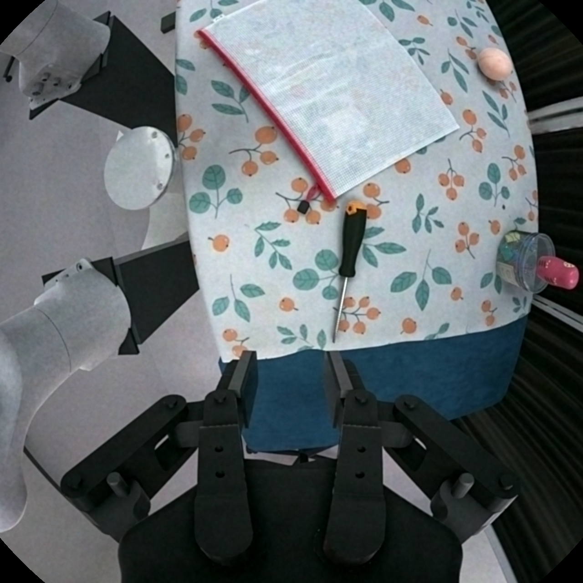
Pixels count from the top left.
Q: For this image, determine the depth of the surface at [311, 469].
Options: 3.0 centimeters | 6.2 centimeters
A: 6.2 centimeters
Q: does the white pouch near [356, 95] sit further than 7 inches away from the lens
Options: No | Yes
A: Yes
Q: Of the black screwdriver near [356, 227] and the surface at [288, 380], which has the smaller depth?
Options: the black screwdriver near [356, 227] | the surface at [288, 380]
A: the black screwdriver near [356, 227]
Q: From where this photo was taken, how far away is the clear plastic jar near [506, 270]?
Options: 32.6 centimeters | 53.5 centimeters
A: 32.6 centimeters
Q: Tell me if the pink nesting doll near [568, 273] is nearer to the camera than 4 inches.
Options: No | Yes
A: No
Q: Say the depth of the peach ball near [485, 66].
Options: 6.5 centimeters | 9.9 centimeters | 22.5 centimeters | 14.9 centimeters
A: 22.5 centimeters
